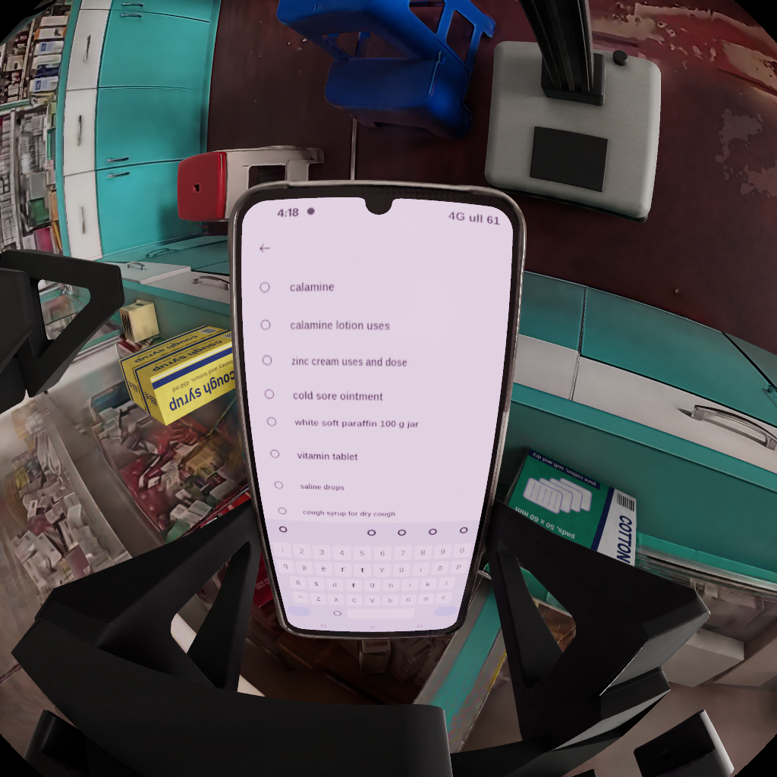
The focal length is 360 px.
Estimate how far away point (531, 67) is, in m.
0.626
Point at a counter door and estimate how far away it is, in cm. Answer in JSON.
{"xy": [619, 331], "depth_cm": 59.8}
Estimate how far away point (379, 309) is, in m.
0.088
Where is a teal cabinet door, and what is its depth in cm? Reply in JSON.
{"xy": [103, 229], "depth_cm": 125.8}
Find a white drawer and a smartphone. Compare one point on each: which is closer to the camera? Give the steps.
White drawer: pixel (69, 169), depth: about 95.5 cm
Smartphone: pixel (358, 506), depth: about 10.4 cm
Compare the depths: 10.4 < 95.5
Answer: smartphone
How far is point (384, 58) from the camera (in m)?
0.737
